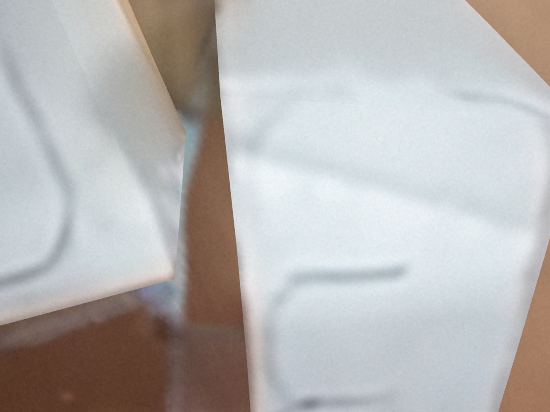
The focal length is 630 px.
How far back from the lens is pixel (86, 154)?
Roughly 83 mm.
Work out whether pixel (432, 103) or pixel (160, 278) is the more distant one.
Pixel (160, 278).
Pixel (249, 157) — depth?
Roughly 67 mm.
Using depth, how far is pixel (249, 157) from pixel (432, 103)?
Roughly 21 mm.
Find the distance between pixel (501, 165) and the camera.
Roughly 71 mm.
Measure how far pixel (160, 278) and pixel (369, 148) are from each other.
Roughly 37 mm.
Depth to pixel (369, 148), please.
Roughly 68 mm.
